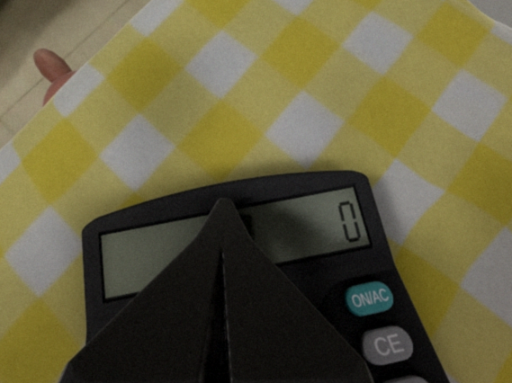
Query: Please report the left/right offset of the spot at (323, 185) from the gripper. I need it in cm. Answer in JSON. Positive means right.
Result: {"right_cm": 4}
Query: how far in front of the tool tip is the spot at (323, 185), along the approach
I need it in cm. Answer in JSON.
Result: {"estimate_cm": 1}
